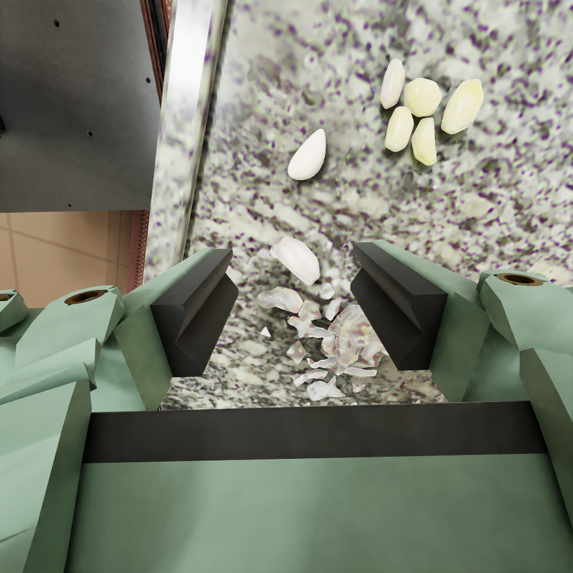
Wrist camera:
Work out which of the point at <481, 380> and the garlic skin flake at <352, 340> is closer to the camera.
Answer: point at <481, 380>
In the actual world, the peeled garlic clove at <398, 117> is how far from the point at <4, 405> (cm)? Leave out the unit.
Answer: 14.9
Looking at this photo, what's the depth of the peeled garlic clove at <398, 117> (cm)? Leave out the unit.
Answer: 10.8
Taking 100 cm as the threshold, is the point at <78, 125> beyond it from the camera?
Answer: No
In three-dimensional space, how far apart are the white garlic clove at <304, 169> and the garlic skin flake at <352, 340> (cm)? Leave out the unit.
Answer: 10.9
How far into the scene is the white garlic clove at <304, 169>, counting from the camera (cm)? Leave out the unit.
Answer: 11.7
